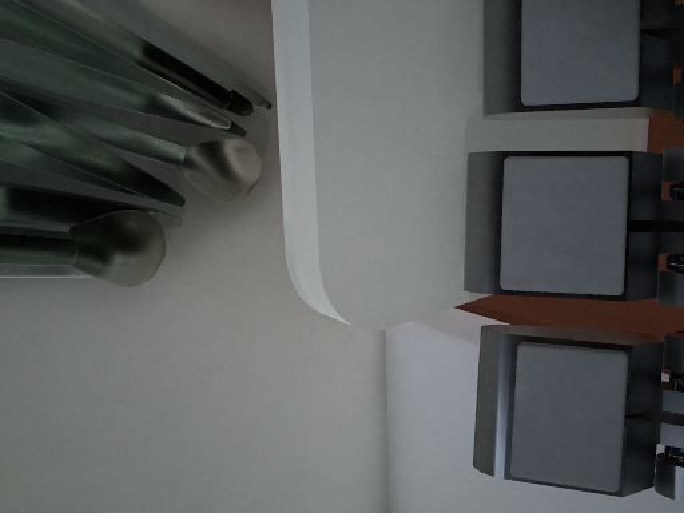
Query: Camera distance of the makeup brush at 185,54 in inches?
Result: 8.8 inches.
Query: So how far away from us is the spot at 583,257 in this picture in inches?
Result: 5.6 inches.
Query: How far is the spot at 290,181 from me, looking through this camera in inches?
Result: 5.8 inches.
